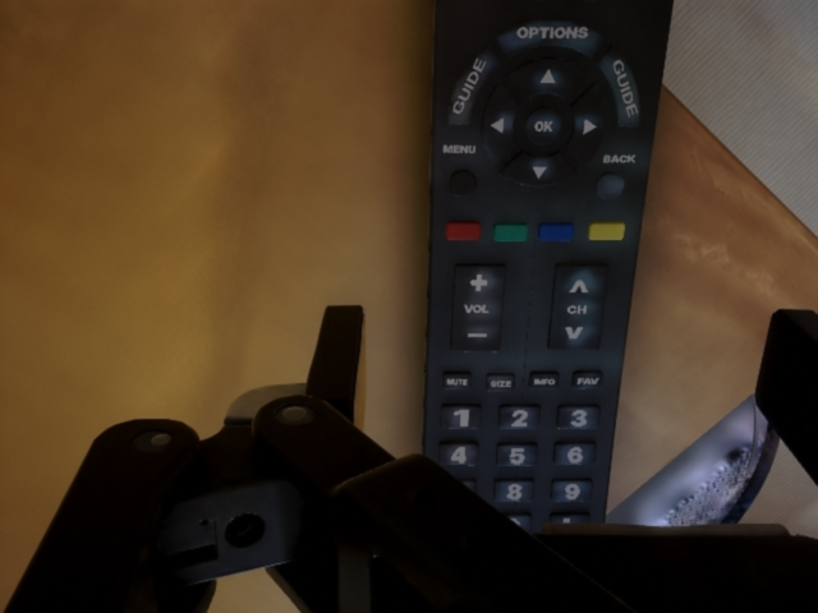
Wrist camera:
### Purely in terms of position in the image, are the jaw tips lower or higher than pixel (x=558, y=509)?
Higher

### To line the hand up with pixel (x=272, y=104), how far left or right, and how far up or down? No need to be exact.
Left 6 centimetres; up 4 centimetres

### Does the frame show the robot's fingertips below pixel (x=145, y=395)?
No

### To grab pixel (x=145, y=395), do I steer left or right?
Left

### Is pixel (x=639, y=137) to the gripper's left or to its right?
Right

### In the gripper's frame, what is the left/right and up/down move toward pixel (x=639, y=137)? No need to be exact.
Right 2 centimetres; up 4 centimetres

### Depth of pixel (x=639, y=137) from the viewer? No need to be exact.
Approximately 17 centimetres

